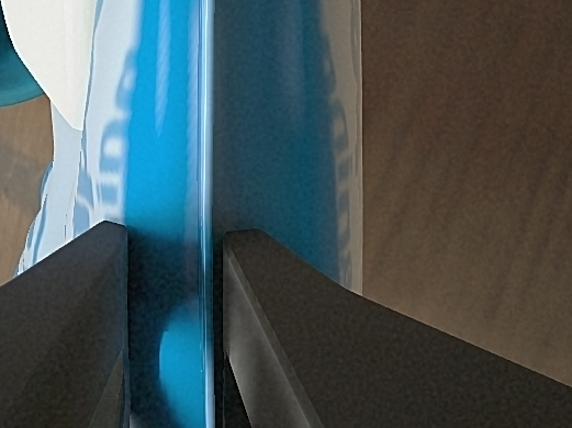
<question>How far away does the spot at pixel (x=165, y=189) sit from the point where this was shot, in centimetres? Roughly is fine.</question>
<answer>It's about 11 centimetres away.</answer>
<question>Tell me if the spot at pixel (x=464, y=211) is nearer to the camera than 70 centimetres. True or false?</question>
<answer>true</answer>
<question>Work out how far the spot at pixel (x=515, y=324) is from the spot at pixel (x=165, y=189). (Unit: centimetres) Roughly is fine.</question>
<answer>roughly 18 centimetres</answer>
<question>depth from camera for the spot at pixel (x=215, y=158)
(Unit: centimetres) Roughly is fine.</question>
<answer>I'd estimate 11 centimetres.</answer>
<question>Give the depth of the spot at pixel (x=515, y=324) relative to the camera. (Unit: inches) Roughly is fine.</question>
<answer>The spot at pixel (x=515, y=324) sits about 11 inches away.</answer>
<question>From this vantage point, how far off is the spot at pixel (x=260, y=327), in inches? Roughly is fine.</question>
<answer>3 inches from the camera.</answer>
